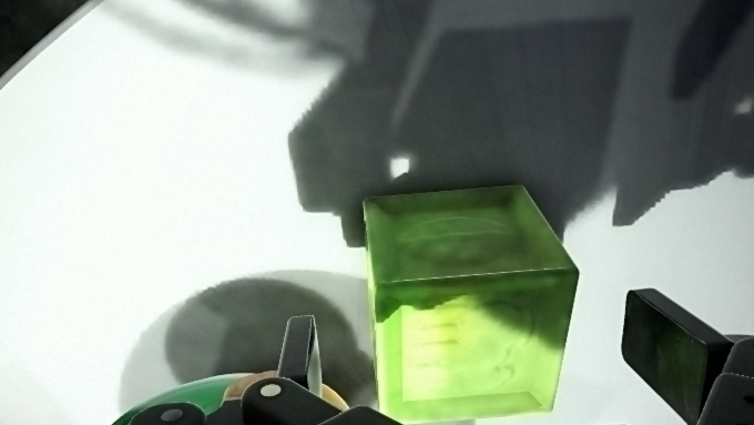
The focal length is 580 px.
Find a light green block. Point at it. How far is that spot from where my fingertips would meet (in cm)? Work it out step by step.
Where the fingertips would meet: at (461, 314), depth ≈ 17.3 cm
Light green block: at (454, 352), depth ≈ 16.7 cm
Ahead = object depth − fingertip depth = 16.7 − 17.3 = -0.6 cm
Right of the fingertips ≈ -0.3 cm
Down from the fingertips ≈ 1.1 cm
Total distance = √(ahead² + right² + down²) = √((-0.6)² + (-0.3)² + 1.1²) = 1.3 cm
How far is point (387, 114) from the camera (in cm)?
17.9
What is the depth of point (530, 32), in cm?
16.6
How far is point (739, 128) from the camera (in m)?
0.185
